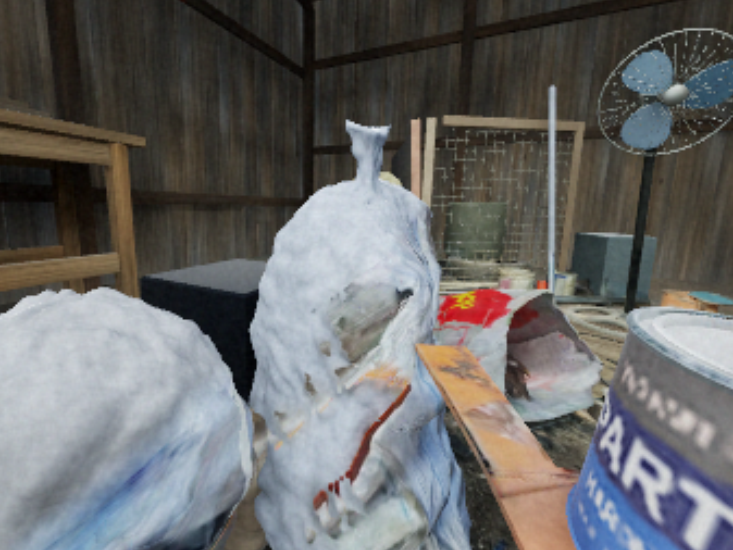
Operator: Is the spot at (x=399, y=453) less than 20 cm away from where the picture was taken? Answer yes or no.
Robot: no
Operator: I'm trying to tell which is farther from the camera, the thin board at (x=514, y=464) or the spot at (x=731, y=342).
Robot: thin board at (x=514, y=464)
Operator: Could you estimate how far the spot at (x=77, y=366) is from the camera, in centimetres? Round it. Just the number.
Robot: 23
Operator: Could you estimate how far the sack at (x=96, y=451) is from the camera, in centimetres? Round it. Just the number.
Robot: 22
Operator: Between the spot at (x=362, y=214) and the thin board at (x=514, y=464), how far is it, in centimetres? Round it. Just the number.
Robot: 28
Operator: How far does the spot at (x=362, y=214) lie from the point of view of this shot, in centimetres? Round it. Just the number.
Robot: 39
Operator: camera to the spot at (x=379, y=509) longer than camera to the spot at (x=116, y=157)? Answer yes or no.
Robot: no
Operator: What depth does the camera see the spot at (x=7, y=346) at, in centimetres? Round it. Just the number.
Robot: 22
